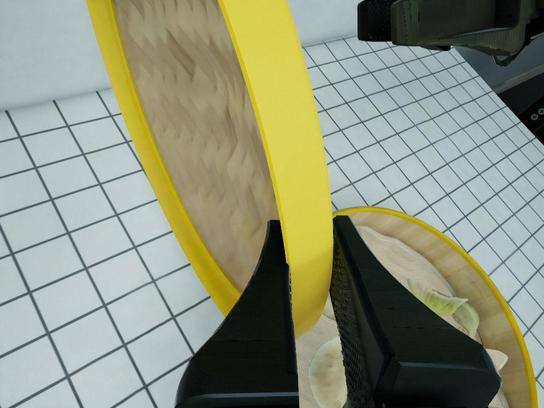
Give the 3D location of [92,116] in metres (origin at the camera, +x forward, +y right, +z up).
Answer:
(0.450, -0.201, 0.098)

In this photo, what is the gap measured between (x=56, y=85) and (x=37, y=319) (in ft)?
0.798

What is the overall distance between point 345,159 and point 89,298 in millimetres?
357

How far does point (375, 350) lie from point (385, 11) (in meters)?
0.235

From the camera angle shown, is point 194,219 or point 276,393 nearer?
point 276,393

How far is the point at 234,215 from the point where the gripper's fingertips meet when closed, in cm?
10.8

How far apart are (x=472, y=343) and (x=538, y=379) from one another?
1.685ft

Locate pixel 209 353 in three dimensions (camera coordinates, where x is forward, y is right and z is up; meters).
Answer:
(0.086, -0.013, -0.032)

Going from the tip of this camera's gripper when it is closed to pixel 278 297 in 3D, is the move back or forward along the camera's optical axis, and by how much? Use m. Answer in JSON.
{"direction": "back", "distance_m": 0.044}

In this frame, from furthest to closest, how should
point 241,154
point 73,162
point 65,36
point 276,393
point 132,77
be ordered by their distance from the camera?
point 73,162, point 65,36, point 132,77, point 241,154, point 276,393

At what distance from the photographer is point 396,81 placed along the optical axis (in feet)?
2.255

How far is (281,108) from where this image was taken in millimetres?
100

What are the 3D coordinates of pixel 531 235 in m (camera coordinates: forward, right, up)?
(0.607, 0.392, -0.048)

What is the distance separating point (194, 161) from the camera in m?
0.288

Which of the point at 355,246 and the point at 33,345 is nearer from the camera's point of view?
the point at 355,246

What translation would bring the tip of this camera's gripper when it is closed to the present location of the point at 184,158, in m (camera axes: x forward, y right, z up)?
(0.150, -0.078, 0.047)

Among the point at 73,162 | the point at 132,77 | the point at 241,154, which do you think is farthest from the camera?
the point at 73,162

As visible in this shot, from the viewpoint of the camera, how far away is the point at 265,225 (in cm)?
20.2

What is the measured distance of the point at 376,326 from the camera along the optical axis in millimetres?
90

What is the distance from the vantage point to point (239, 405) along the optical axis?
78mm

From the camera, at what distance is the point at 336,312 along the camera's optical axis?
0.137 metres

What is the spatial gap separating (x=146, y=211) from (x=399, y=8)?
303mm

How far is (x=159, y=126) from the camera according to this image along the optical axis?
311 mm

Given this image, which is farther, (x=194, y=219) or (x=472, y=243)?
(x=472, y=243)

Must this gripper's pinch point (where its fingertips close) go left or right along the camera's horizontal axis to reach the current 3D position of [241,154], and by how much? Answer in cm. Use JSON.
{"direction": "left", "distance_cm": 3.0}

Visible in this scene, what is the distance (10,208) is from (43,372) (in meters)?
0.152

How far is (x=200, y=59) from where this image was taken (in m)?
0.224
